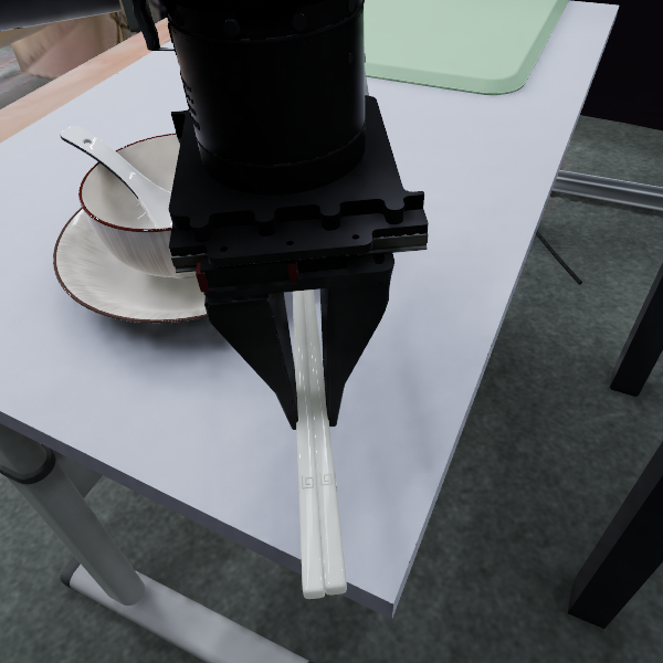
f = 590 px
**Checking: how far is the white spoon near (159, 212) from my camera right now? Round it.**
~0.40 m

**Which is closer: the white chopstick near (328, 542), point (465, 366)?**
The white chopstick near (328, 542)

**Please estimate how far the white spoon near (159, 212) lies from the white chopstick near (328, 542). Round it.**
~0.28 m

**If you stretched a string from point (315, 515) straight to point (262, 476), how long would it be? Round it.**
~0.10 m

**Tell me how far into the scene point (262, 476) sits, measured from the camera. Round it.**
~0.30 m

